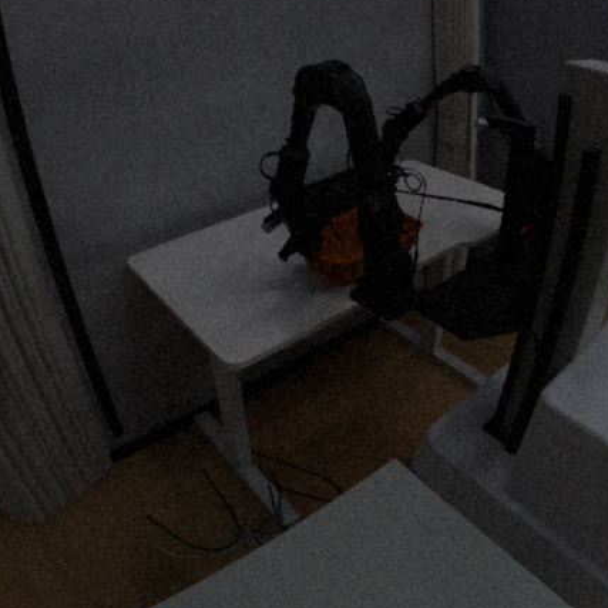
camera-to-point (207, 264) distance: 1.3 m
point (306, 63) depth (from camera): 1.5 m
which farther point (154, 60) vs point (473, 536): Point (154, 60)
distance from point (6, 410) to point (473, 536): 1.2 m
